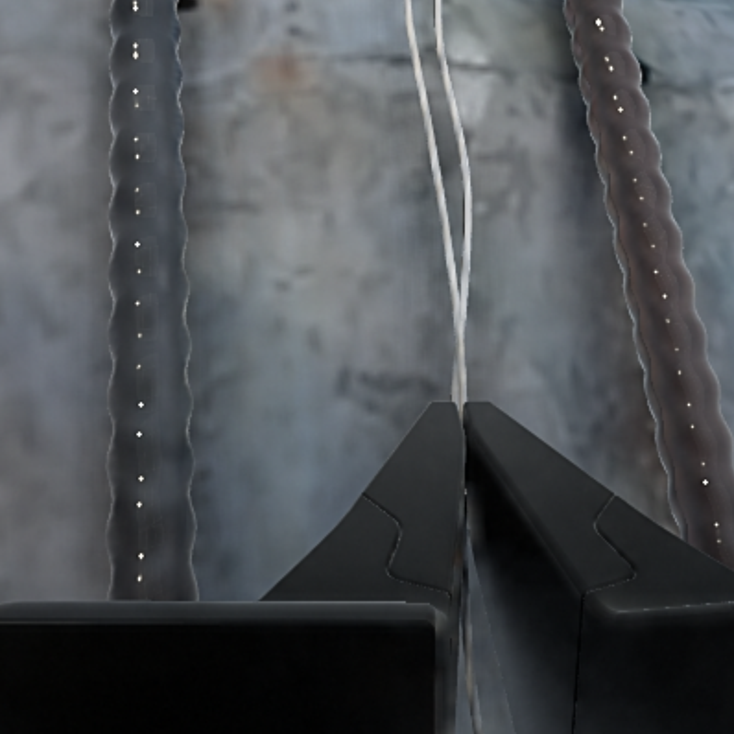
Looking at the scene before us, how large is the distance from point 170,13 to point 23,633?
100 mm

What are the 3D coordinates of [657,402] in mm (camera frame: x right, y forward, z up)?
(48, 118, -5)

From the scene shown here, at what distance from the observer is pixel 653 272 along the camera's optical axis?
0.117 metres

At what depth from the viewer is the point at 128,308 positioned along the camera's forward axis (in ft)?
0.320

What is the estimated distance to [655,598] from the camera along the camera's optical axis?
0.060 metres

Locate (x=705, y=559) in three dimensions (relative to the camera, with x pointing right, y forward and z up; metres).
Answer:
(0.030, 0.066, -0.016)

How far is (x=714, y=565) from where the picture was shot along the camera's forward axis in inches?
2.55

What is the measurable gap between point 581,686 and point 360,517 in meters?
0.024

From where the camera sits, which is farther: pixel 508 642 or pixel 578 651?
pixel 508 642

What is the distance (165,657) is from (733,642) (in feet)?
0.097

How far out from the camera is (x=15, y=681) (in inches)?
1.60

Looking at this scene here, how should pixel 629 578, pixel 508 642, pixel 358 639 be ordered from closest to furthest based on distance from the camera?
pixel 358 639 < pixel 629 578 < pixel 508 642

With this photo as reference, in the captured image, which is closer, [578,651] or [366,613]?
[366,613]

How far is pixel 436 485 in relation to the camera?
8.1cm

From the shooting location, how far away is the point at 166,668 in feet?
0.131

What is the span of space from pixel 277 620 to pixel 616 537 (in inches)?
1.65

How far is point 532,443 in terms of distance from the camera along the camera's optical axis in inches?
3.63

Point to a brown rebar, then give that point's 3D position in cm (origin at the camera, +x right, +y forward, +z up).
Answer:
[650, 277], at (4.8, 11.7, 1.6)
